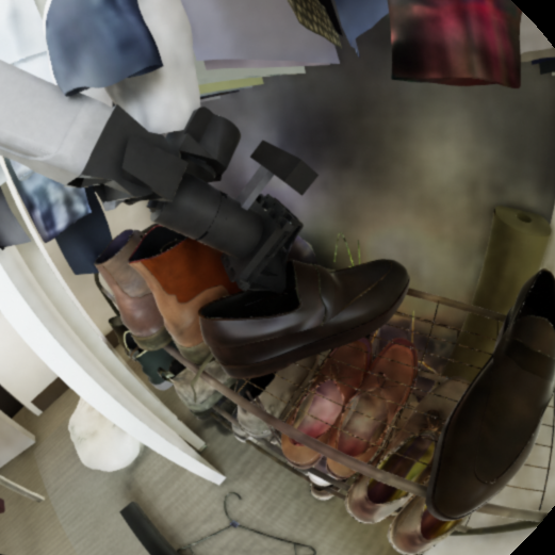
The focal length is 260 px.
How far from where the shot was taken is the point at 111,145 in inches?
5.29

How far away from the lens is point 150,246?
33.5cm

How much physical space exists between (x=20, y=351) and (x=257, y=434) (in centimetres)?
117.0

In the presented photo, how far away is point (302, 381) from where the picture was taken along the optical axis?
19.50 inches

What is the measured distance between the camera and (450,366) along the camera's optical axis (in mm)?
645

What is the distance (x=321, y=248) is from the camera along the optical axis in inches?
30.57

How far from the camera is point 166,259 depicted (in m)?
0.28

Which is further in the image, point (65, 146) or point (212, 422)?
point (212, 422)

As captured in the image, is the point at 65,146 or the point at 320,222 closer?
the point at 65,146

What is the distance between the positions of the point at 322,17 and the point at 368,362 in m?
0.64

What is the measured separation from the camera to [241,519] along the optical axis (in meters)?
0.51

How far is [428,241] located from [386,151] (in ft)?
0.77

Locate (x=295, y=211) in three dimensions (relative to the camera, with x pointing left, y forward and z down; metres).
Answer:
(-0.054, 0.745, -0.192)

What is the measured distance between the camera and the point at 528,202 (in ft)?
1.16

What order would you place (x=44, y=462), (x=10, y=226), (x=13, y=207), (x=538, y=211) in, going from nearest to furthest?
(x=10, y=226) → (x=13, y=207) → (x=538, y=211) → (x=44, y=462)

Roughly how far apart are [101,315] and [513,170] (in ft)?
5.23

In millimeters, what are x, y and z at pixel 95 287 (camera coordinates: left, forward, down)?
(864, 1031, 47)
